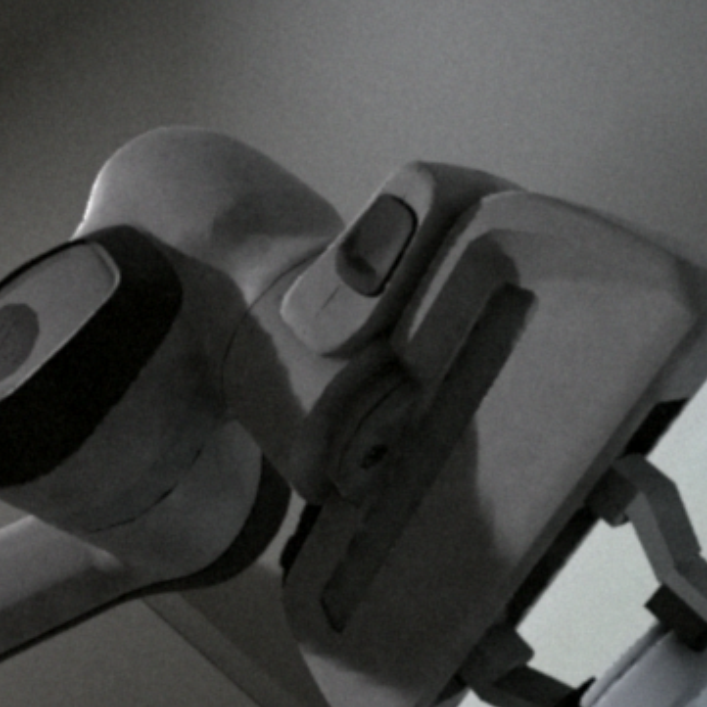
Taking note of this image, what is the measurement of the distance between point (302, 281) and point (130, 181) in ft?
0.369

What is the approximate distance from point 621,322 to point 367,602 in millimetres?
131

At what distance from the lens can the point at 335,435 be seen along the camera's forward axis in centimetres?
24.4

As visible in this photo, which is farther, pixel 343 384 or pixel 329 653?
pixel 329 653

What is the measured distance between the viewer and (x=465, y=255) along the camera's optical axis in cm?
21.4

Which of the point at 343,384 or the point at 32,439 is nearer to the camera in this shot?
the point at 343,384

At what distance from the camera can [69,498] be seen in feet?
0.892

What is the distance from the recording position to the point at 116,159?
329 mm

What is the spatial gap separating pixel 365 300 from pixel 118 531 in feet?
0.499

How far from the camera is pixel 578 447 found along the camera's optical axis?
197 mm

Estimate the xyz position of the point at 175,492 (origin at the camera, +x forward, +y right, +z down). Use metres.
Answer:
(0.301, -0.072, 0.056)

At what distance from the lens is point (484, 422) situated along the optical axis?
0.219 metres

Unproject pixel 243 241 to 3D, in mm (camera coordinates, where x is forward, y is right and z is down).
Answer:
(277, -40, -40)

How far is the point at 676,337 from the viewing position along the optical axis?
18.0 centimetres

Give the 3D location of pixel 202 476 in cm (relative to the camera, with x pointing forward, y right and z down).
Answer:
(31.0, -6.2, 5.2)

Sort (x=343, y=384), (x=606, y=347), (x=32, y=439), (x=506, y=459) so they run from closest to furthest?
(x=606, y=347)
(x=506, y=459)
(x=343, y=384)
(x=32, y=439)

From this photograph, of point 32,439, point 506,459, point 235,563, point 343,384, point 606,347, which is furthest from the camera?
point 235,563

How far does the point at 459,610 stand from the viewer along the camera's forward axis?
8.87 inches

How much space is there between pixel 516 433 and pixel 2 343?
7.17 inches

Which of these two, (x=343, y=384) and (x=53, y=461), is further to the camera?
(x=53, y=461)

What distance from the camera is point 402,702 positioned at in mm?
243

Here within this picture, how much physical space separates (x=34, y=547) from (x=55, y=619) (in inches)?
1.49

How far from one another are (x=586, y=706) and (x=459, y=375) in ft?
0.328
